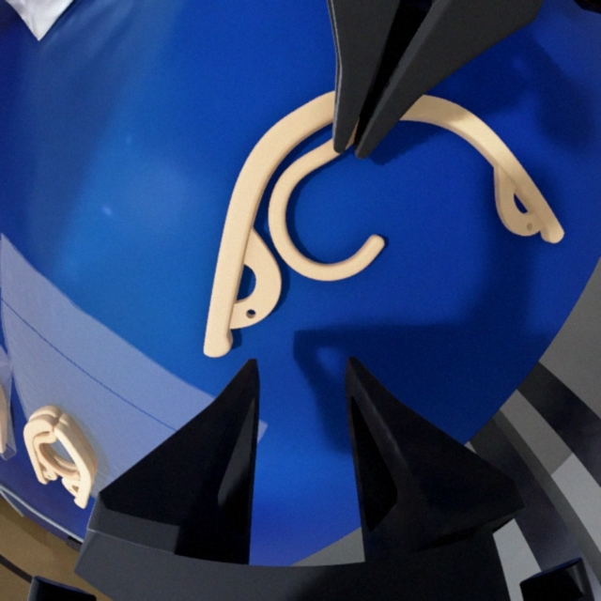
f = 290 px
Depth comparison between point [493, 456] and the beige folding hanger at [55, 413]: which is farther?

Point [493, 456] is further.

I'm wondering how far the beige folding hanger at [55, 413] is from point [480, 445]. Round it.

Around 17 inches.

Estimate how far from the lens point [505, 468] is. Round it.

That's 10 inches.

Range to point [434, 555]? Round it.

The camera is 1 inch from point [434, 555].

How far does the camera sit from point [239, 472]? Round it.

3 inches, roughly.

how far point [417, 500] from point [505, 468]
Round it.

Approximately 13 inches.

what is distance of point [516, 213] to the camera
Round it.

Approximately 4 inches.

